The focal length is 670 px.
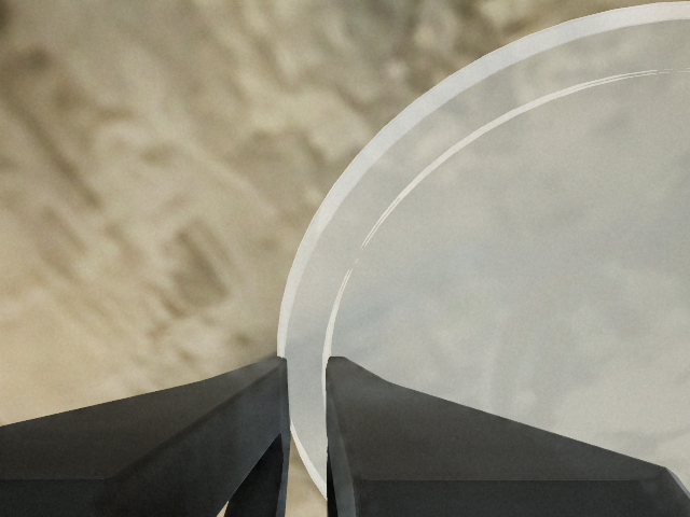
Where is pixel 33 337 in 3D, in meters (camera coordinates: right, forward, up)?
(-0.051, 0.110, -0.013)

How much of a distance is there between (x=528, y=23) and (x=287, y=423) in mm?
69

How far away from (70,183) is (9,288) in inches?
0.86

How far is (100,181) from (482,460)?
0.076 meters

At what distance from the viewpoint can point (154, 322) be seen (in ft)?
0.357

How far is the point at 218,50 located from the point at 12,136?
3.2cm

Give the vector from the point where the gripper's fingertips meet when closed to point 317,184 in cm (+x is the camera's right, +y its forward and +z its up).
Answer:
(0.2, -1.4, 3.3)

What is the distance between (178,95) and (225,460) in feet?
0.172

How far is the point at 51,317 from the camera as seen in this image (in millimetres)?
108

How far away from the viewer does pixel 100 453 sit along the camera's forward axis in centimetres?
4.2

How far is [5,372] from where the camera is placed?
11.3 centimetres

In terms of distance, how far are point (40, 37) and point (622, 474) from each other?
3.40 inches

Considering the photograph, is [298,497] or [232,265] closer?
[232,265]

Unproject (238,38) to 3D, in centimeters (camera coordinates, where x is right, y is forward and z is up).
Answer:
(-1.4, 8.9, 2.9)

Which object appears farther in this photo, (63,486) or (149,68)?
(149,68)

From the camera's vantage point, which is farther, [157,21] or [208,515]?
[157,21]

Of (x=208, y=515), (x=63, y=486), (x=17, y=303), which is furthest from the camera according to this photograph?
(x=17, y=303)

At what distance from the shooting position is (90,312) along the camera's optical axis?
0.108 metres

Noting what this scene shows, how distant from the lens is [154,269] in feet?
0.343

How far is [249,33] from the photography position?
0.088 meters

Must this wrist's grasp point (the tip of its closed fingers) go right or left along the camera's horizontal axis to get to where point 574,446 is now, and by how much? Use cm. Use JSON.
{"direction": "right", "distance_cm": 2.1}

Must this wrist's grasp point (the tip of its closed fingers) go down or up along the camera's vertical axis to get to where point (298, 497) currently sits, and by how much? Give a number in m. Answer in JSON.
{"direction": "down", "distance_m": 0.023}

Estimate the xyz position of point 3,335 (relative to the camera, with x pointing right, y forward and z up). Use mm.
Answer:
(-56, 110, -13)

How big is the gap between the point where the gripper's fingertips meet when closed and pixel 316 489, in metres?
0.025

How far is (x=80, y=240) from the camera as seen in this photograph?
0.102m

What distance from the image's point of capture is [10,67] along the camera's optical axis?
0.090 m

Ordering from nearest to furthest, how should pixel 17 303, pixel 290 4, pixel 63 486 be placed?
pixel 63 486, pixel 290 4, pixel 17 303
